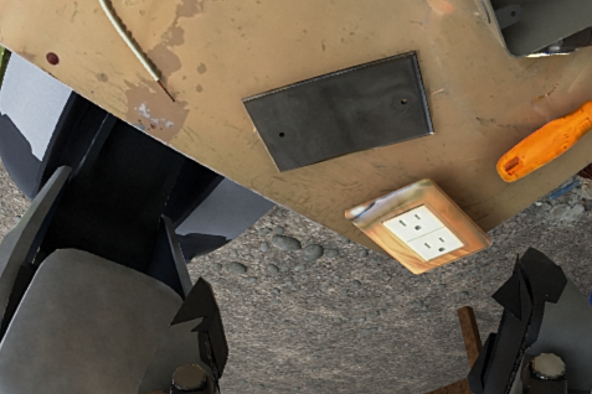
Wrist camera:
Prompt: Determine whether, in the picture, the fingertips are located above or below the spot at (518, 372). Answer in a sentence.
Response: In the picture, the fingertips are above the spot at (518, 372).

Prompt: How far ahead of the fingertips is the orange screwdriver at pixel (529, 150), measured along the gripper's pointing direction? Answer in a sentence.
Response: Only counting the approach direction, the orange screwdriver at pixel (529, 150) is forward of the fingertip plane by 15.2 centimeters.

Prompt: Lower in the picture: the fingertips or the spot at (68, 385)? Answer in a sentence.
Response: The spot at (68, 385) is lower in the picture.

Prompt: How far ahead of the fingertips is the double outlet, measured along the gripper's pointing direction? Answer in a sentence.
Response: Only counting the approach direction, the double outlet is forward of the fingertip plane by 16.0 centimeters.

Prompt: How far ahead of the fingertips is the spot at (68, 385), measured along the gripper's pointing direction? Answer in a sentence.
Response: Only counting the approach direction, the spot at (68, 385) is forward of the fingertip plane by 2.4 centimeters.

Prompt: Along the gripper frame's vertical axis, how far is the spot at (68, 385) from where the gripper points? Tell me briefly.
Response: Shift 12.1 centimeters down.

